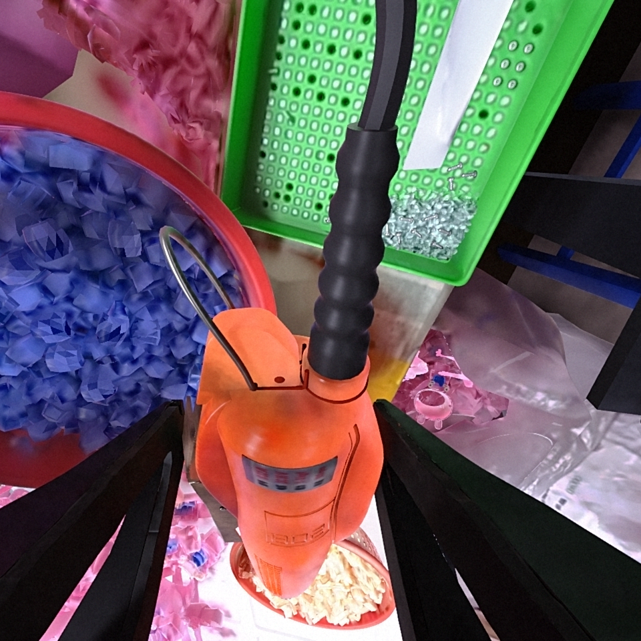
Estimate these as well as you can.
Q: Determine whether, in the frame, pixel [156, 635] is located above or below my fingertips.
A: below
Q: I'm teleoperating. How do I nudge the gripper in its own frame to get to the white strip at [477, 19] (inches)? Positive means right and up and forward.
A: [3.6, 4.7, 5.1]
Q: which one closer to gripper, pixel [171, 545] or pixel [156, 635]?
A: pixel [171, 545]
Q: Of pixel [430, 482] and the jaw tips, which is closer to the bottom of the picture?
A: pixel [430, 482]
